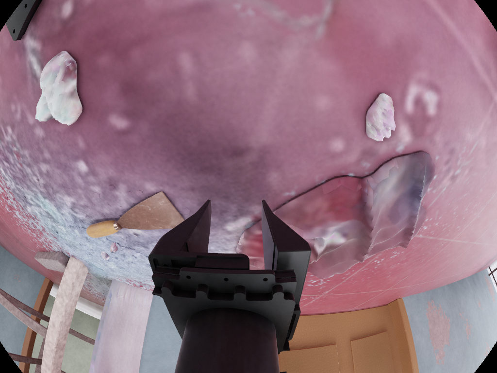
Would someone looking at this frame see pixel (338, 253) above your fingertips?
No.
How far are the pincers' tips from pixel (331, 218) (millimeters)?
Roughly 140 millimeters.
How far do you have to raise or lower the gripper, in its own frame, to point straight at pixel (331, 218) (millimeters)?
Down 44 millimeters.
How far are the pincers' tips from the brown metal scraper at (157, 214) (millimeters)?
Roughly 147 millimeters.
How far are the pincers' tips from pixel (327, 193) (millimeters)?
Roughly 113 millimeters.
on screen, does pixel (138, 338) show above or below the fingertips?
Below.
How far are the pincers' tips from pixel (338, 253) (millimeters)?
Roughly 228 millimeters.
